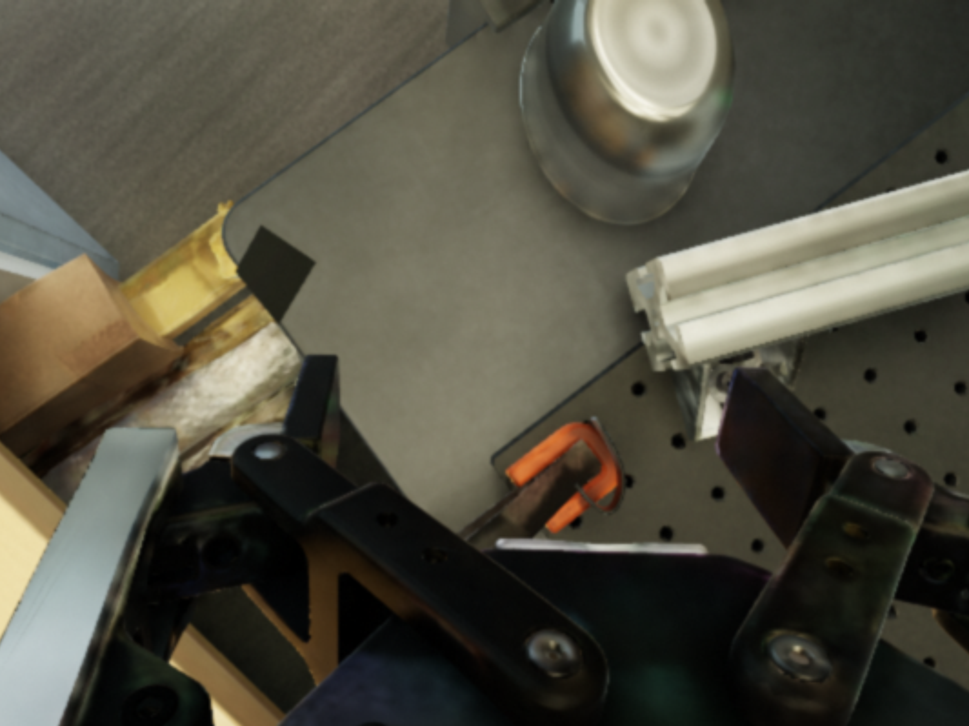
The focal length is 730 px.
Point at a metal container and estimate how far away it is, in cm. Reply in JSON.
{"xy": [669, 62], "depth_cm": 23.9}
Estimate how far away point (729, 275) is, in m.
0.25
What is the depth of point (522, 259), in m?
0.30
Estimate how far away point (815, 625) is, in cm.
8.0
